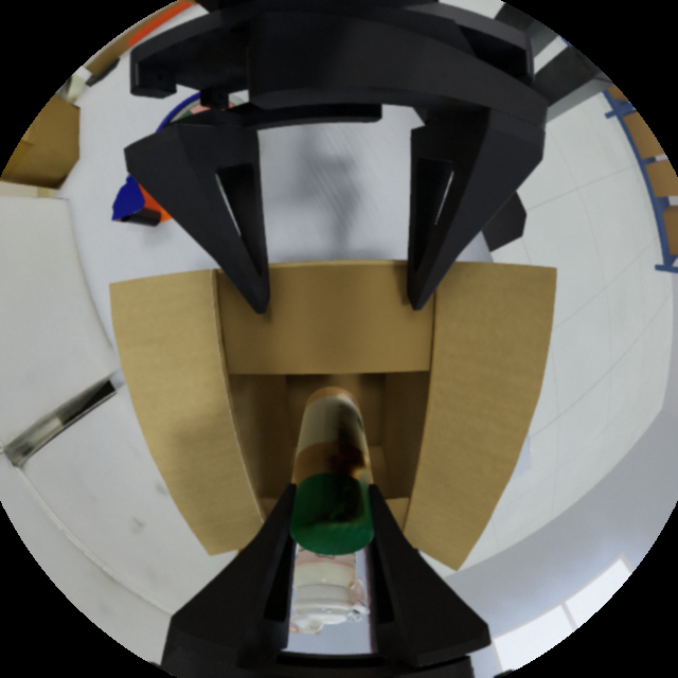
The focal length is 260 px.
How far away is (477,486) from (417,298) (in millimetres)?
100

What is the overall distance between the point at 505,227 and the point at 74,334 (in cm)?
104.4

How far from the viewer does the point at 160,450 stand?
0.106 meters

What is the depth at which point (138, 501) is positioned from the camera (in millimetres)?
190

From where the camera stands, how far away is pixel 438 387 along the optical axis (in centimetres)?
11.7

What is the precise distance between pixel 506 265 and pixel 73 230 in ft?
1.579

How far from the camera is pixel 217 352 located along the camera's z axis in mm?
115

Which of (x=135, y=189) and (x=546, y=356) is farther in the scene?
(x=135, y=189)

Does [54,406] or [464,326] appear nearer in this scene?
[464,326]

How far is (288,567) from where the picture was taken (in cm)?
7.3

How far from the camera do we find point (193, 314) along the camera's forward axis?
0.105 metres

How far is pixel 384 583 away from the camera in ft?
0.223

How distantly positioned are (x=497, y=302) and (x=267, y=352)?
10.3 centimetres

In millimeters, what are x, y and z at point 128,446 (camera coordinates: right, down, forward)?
(-252, 129, 219)

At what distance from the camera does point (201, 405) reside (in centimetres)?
11.5

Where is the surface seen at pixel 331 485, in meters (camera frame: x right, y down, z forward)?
(-0.003, 0.055, 0.087)
